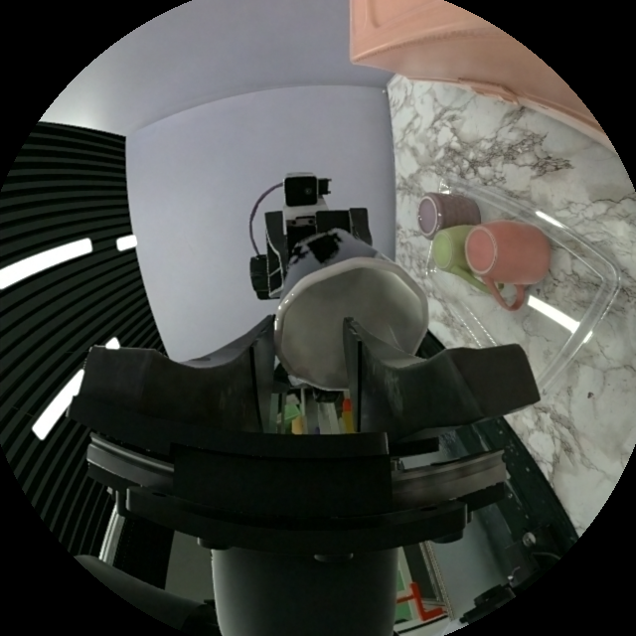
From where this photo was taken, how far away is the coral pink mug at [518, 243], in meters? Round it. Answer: 0.18
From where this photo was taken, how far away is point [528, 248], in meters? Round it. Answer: 0.18
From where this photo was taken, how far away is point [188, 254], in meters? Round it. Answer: 0.72
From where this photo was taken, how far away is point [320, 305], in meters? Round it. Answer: 0.20
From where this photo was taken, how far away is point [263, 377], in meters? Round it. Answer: 0.11
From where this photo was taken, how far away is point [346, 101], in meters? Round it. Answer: 0.53
